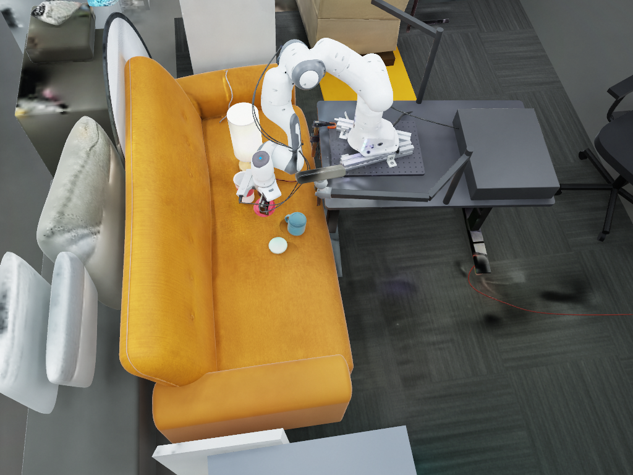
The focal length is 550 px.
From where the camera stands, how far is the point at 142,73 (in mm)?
2491

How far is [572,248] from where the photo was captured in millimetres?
3142

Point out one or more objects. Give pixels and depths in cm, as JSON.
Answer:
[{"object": "blue mug", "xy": [295, 227], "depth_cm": 250.3}]

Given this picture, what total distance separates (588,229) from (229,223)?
82.38 inches

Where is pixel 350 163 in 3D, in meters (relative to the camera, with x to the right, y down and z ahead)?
(0.146, -0.315, 2.347)

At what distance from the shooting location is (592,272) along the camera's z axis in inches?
120.98

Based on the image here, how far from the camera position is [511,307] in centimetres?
294.1

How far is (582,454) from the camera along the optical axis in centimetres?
258.6

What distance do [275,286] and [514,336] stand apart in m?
1.313

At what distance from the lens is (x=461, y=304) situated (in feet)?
9.630

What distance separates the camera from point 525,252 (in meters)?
3.114

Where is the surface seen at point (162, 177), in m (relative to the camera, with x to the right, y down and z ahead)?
(-0.633, -0.245, 2.262)

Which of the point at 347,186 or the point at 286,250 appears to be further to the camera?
the point at 286,250

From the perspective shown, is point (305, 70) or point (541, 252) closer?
point (305, 70)

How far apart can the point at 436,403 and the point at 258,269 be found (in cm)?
108.7

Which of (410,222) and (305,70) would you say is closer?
(305,70)

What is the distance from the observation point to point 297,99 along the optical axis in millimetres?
3600

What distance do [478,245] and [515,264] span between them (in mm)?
243
